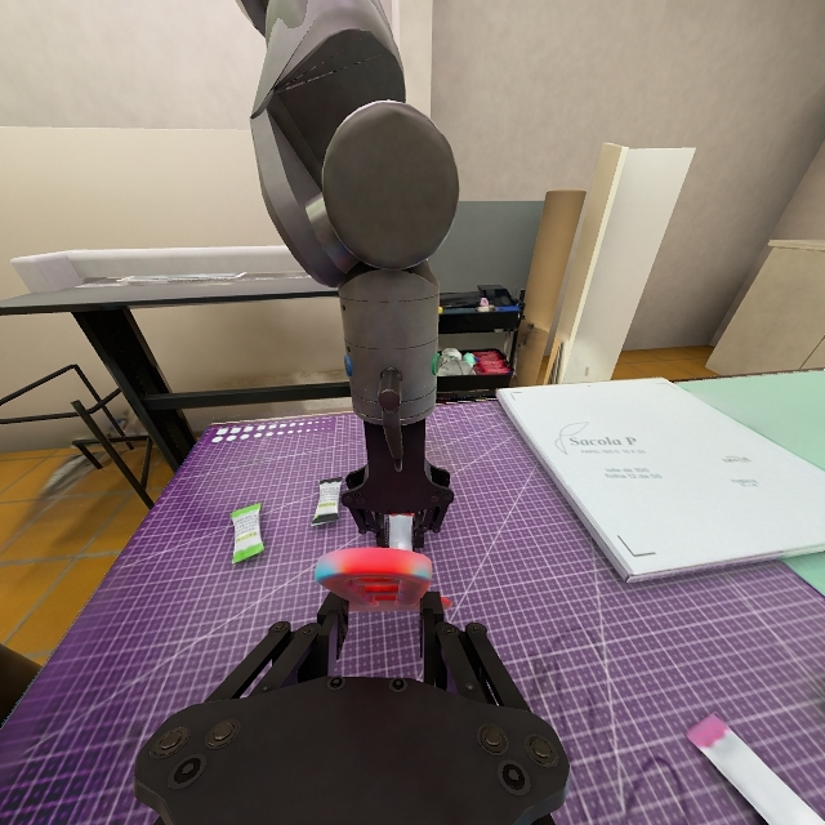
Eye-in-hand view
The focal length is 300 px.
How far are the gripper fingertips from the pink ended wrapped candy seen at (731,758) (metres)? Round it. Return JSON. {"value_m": 0.22}
